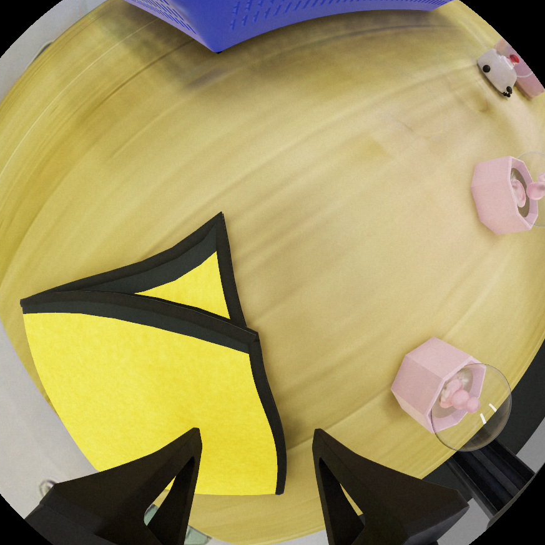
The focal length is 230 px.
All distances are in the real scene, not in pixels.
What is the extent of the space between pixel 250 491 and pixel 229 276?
134 mm

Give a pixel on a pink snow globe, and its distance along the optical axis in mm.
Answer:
(446,387), 76 mm

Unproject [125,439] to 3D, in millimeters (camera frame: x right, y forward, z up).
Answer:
(-86, 94, -99)

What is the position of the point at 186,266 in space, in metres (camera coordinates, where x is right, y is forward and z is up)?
(-0.036, 0.095, 0.002)

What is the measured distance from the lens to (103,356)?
0.295 ft

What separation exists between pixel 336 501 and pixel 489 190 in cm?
17.6

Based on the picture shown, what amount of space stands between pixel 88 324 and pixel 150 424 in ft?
0.204

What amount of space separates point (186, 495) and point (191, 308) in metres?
0.083

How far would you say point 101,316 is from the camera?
0.089 m

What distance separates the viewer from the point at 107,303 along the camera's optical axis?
0.088 m

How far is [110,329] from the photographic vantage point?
9.0 cm

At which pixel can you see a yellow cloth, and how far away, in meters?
[167,338], 0.091 meters

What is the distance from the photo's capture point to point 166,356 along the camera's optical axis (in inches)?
3.59

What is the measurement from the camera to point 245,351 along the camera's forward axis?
0.093 meters

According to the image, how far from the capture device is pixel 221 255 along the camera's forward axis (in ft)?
0.310

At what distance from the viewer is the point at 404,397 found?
3.82 inches
